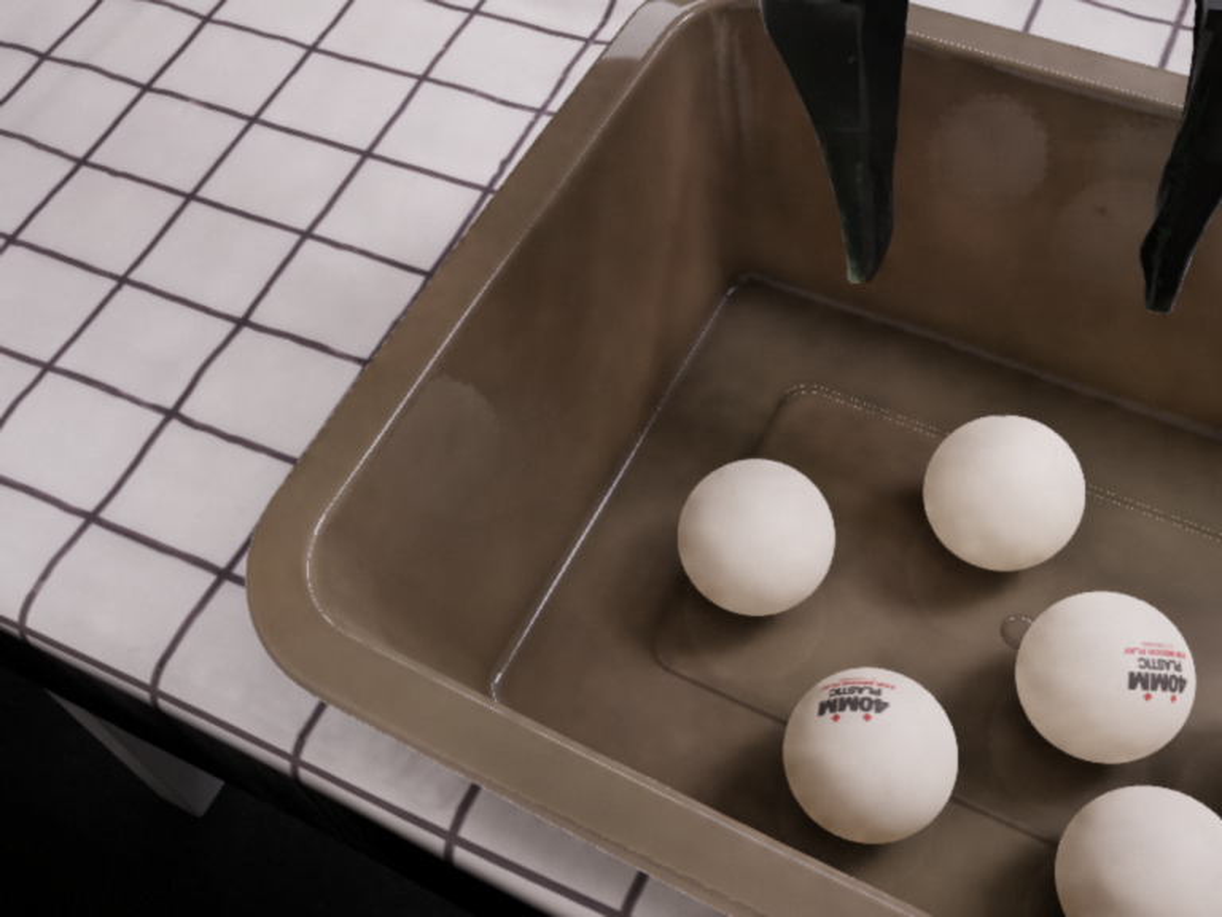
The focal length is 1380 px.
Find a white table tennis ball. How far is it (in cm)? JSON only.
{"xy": [750, 518], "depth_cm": 33.6}
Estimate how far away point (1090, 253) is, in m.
0.37
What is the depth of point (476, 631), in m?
0.35
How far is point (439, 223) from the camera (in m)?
0.46
